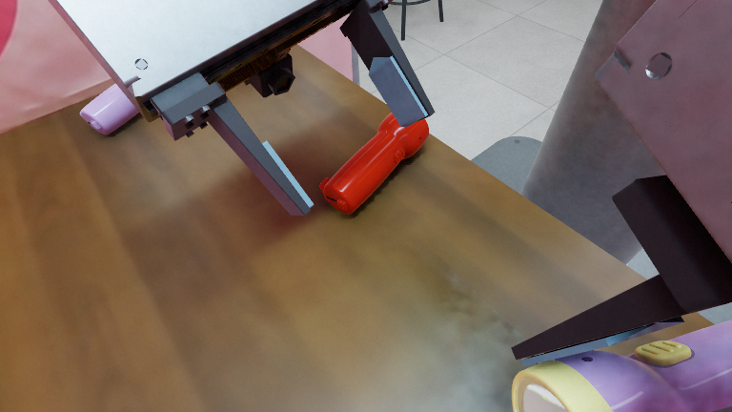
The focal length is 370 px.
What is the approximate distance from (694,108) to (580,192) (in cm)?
36.0

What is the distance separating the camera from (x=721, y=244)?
63 mm

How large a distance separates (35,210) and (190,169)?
14.5cm

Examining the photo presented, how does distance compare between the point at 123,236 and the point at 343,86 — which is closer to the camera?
the point at 123,236

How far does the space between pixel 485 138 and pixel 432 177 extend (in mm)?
1217

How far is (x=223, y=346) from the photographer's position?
269 mm

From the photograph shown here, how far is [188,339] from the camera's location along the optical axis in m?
0.274

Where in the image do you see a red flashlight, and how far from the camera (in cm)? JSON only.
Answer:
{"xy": [337, 190], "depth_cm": 31.4}

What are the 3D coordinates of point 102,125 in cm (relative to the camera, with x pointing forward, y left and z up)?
(40.7, 28.7, 8.8)

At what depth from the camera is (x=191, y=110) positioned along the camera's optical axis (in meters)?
0.159

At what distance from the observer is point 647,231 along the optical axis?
0.077 metres

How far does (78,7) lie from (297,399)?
9.28 inches

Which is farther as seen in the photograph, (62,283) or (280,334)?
(62,283)

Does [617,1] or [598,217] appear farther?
[598,217]

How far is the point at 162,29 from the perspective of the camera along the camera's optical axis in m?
0.152

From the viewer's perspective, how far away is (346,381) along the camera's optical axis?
0.251 metres

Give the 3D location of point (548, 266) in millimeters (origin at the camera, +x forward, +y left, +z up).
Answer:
(298, -145, -48)

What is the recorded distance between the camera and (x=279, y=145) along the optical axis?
1.322ft
